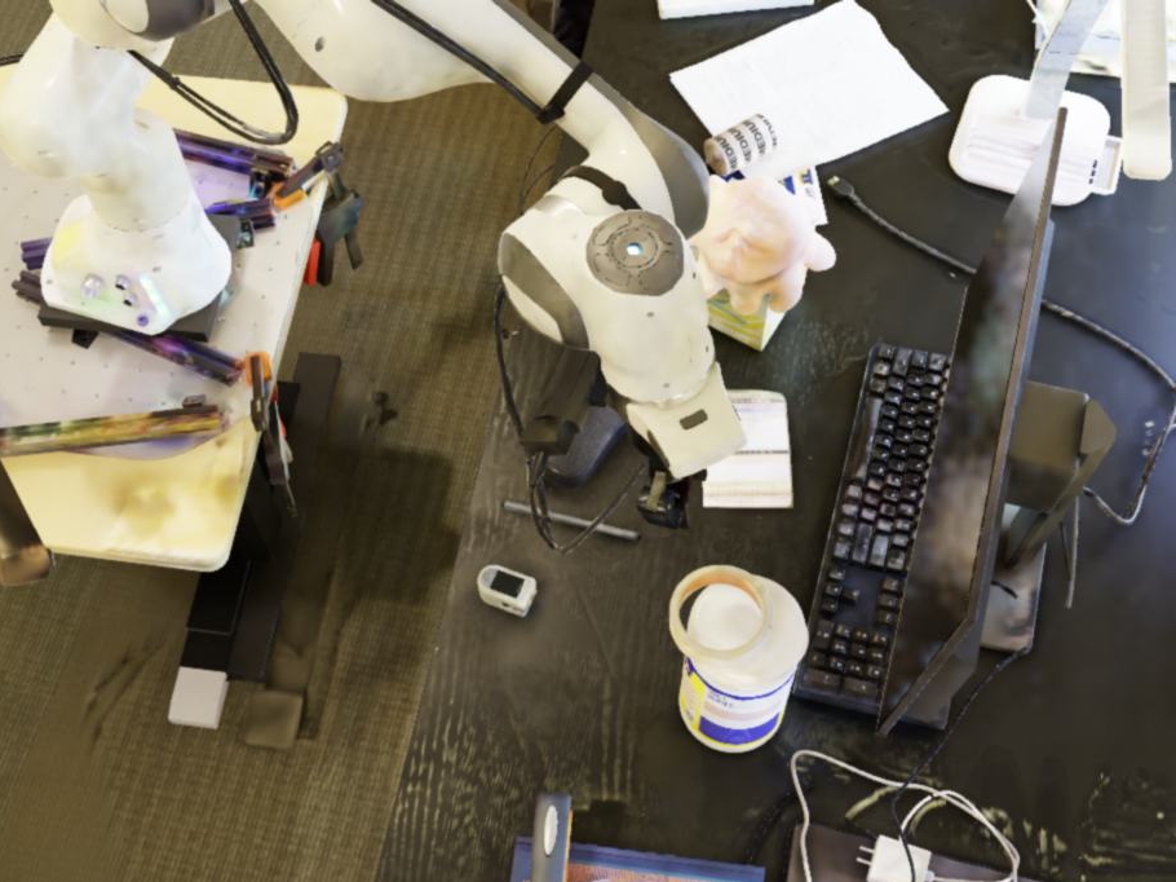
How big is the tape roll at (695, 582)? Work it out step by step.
True span ≈ 9.6 cm
Edge pixels: (721, 565), (721, 668)
Span in pixels = 668 - 565 = 103 px
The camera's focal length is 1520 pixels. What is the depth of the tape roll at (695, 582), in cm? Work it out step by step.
Distance from the camera = focal length · true span / span in pixels = 1520 · 9.6 / 103 = 141.7 cm
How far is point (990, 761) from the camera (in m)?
1.550
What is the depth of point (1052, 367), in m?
1.762
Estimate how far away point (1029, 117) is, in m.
1.900
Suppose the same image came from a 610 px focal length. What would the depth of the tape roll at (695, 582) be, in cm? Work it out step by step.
Distance from the camera = focal length · true span / span in pixels = 610 · 9.6 / 103 = 56.9 cm
